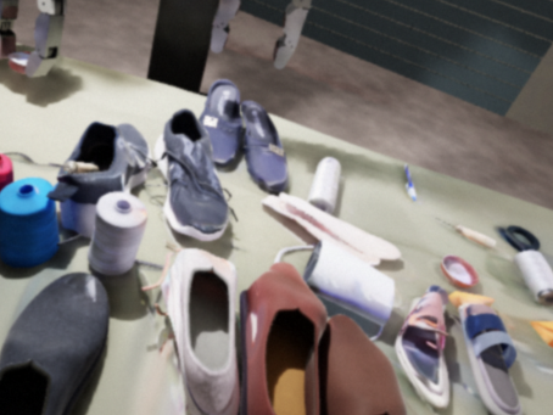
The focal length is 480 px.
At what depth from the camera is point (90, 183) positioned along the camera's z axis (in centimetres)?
60.9

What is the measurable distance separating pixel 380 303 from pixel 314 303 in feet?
0.424

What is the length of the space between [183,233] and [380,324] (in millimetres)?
303

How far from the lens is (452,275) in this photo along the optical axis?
33.79 inches

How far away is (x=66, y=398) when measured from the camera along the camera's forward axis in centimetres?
45.8

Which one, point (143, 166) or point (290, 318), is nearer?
point (290, 318)

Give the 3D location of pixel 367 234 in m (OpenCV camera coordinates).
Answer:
(0.156, 0.045, 0.858)

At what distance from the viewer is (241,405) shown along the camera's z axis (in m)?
0.536

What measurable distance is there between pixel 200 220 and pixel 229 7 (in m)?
0.365

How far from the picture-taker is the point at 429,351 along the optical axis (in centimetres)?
68.6

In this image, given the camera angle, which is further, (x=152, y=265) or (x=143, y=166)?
(x=143, y=166)

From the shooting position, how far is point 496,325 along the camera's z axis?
0.708 m

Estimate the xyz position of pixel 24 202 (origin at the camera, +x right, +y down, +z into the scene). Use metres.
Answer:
(-0.302, -0.006, 0.563)

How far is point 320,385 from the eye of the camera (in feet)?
1.906

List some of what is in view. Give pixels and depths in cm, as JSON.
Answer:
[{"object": "white cylinder", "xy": [353, 284], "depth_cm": 68.5}, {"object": "dark shoe", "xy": [44, 355], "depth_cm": 44.3}, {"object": "brown loafer", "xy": [292, 401], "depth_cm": 55.2}, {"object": "pale thread cone", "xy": [116, 231], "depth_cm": 54.3}]

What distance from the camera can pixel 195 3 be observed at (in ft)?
3.577

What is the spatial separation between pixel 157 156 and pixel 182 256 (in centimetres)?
29.8
